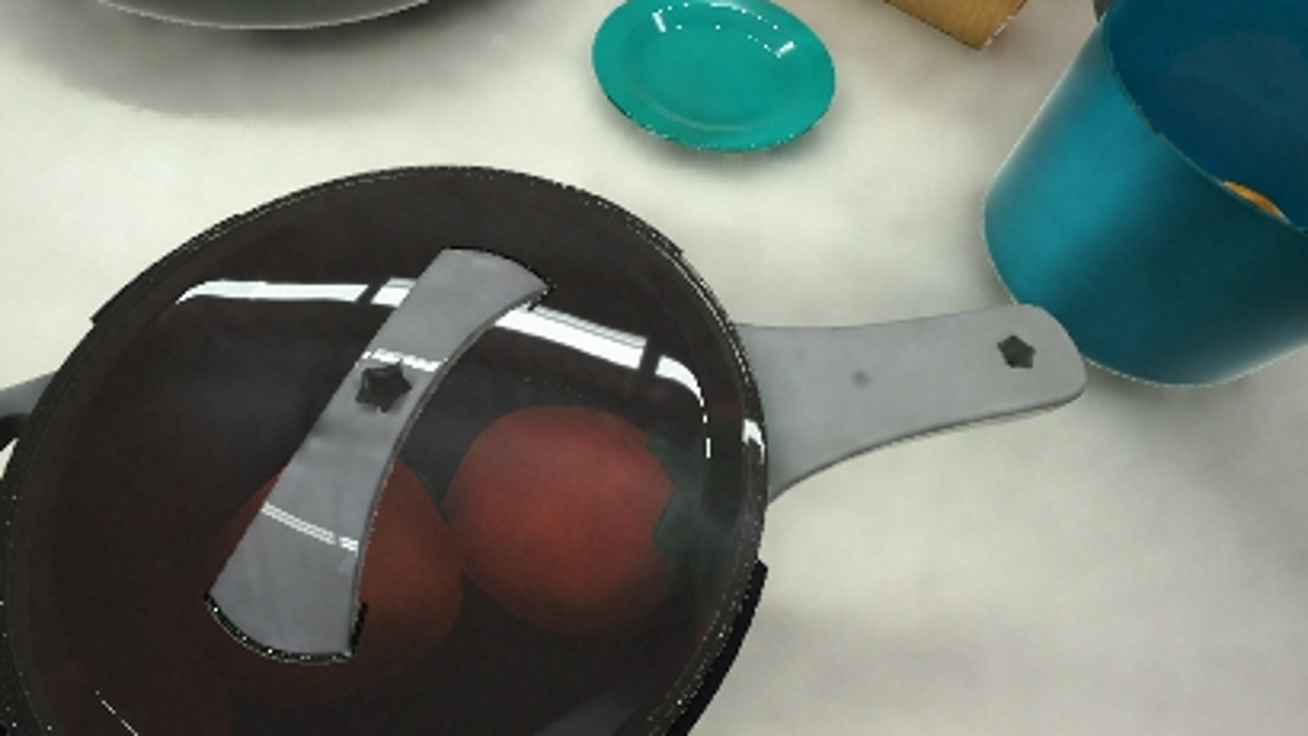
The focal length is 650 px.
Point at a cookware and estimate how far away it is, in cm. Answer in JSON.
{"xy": [219, 667], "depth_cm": 8.0}
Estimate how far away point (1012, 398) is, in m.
0.127
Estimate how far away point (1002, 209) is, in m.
0.225
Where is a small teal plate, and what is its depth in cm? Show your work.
Position in the image: (721, 75)
Edges: (595, 39), (830, 98)
Size in pixels = sqrt((830 - 595)^2 + (98 - 39)^2) = 242 px
True size: about 9.9 cm
Depth = focal length * true size / size in pixels = 650 * 9.9 / 242 = 26.6 cm
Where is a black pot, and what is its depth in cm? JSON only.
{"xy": [842, 388], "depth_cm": 12.4}
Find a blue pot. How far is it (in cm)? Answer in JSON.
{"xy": [1124, 180], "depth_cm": 17.4}
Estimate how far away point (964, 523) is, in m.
0.190
